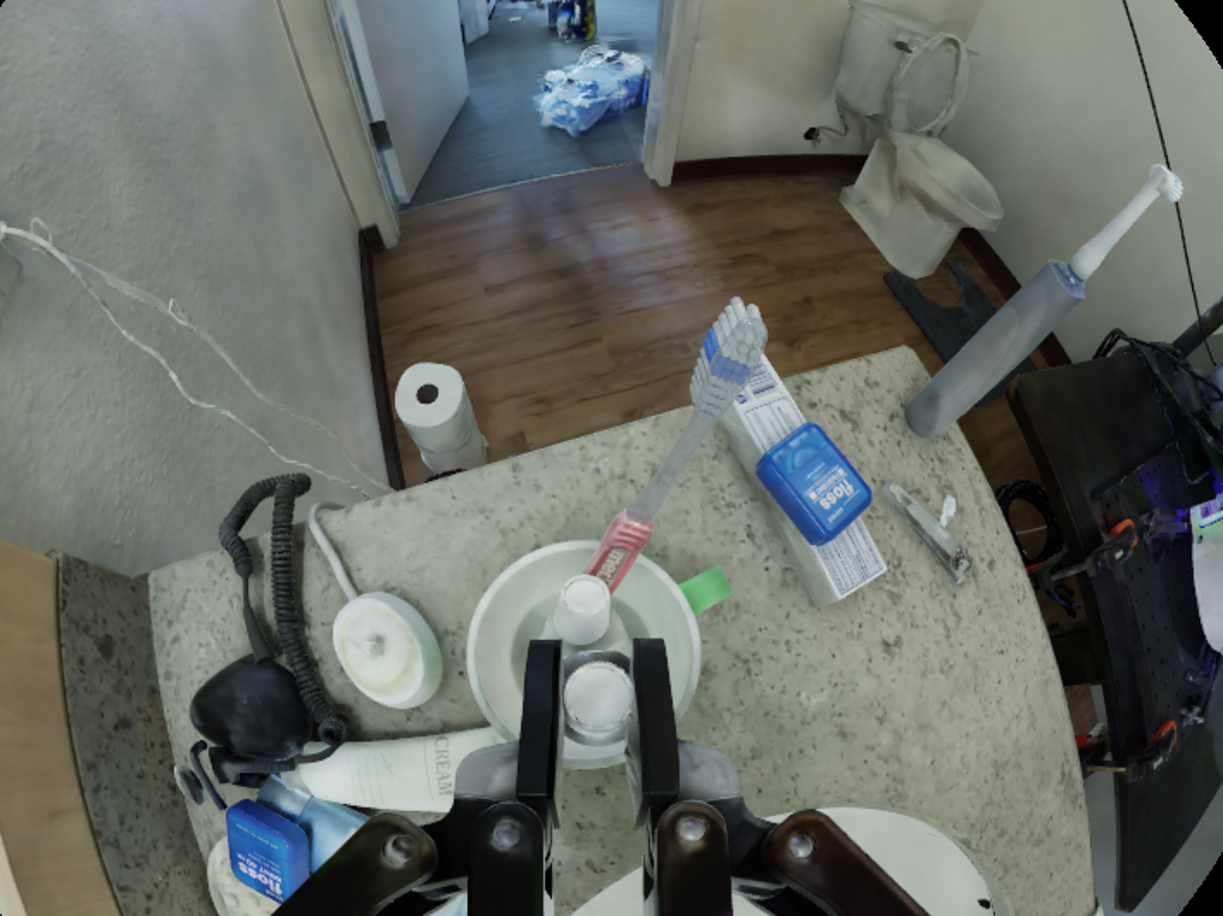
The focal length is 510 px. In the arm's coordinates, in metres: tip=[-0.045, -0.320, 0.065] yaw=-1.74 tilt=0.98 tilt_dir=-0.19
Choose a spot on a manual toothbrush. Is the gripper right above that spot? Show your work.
Manual toothbrush: at (725, 368)
Spot straight below the gripper: (596, 663)
Offset right in the image: about 0.029 m
Offset up in the image: about 0.064 m
Image right, in the arm's axes = (cos(yaw), sin(yaw)) = (cos(-1.74), sin(-1.74)) = (-0.168, -0.986)
Image up, in the arm's axes = (-sin(yaw), cos(yaw)) = (0.986, -0.168)
Move = offset right * image right + offset up * image up = 0.029 * (-0.168, -0.986) + 0.064 * (0.986, -0.168) = (0.058, -0.039) m
Goal = tip + move = (-0.045, -0.320) + (0.058, -0.039) = (0.013, -0.359) m
Distance to move = sqrt(0.058^2 + (-0.039)^2) = 0.070 m
Lined up (within 0.02 m)? 0.070 >= 0.02, so no
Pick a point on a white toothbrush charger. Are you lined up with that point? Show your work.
White toothbrush charger: at (383, 623)
Spot straight below the gripper: (596, 663)
Offset right in the image: about -0.094 m
Offset up in the image: about 0.015 m
Image right, in the arm's axes = (cos(yaw), sin(yaw)) = (cos(-1.74), sin(-1.74)) = (-0.168, -0.986)
Image up, in the arm's axes = (-sin(yaw), cos(yaw)) = (0.986, -0.168)
Move = offset right * image right + offset up * image up = -0.094 * (-0.168, -0.986) + 0.015 * (0.986, -0.168) = (0.031, 0.090) m
Goal = tip + move = (-0.045, -0.320) + (0.031, 0.090) = (-0.014, -0.230) m
Distance to move = sqrt(0.031^2 + 0.090^2) = 0.095 m
Lined up (within 0.02 m)? 0.095 >= 0.02, so no
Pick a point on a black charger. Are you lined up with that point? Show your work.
Black charger: at (273, 716)
Spot straight below the gripper: (596, 663)
Offset right in the image: about -0.149 m
Offset up in the image: about -0.038 m
Image right, in the arm's axes = (cos(yaw), sin(yaw)) = (cos(-1.74), sin(-1.74)) = (-0.168, -0.986)
Image up, in the arm's axes = (-sin(yaw), cos(yaw)) = (0.986, -0.168)
Move = offset right * image right + offset up * image up = -0.149 * (-0.168, -0.986) + (-0.038) * (0.986, -0.168) = (-0.012, 0.153) m
Goal = tip + move = (-0.045, -0.320) + (-0.012, 0.153) = (-0.057, -0.167) m
Distance to move = sqrt((-0.012)^2 + 0.153^2) = 0.153 m
Lined up (within 0.02 m)? 0.153 >= 0.02, so no
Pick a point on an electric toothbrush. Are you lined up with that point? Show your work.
Electric toothbrush: at (1044, 316)
Spot straight below the gripper: (596, 663)
Offset right in the image: about 0.215 m
Offset up in the image: about 0.128 m
Image right, in the arm's axes = (cos(yaw), sin(yaw)) = (cos(-1.74), sin(-1.74)) = (-0.168, -0.986)
Image up, in the arm's axes = (-sin(yaw), cos(yaw)) = (0.986, -0.168)
Move = offset right * image right + offset up * image up = 0.215 * (-0.168, -0.986) + 0.128 * (0.986, -0.168) = (0.090, -0.233) m
Goal = tip + move = (-0.045, -0.320) + (0.090, -0.233) = (0.045, -0.553) m
Distance to move = sqrt(0.090^2 + (-0.233)^2) = 0.250 m
Lined up (within 0.02 m)? 0.250 >= 0.02, so no
